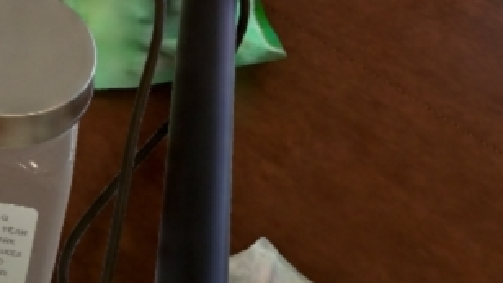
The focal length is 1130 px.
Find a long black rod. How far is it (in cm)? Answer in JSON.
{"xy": [201, 131], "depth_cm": 32.5}
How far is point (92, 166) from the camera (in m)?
0.382
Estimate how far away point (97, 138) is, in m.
0.391
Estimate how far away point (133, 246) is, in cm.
36.1
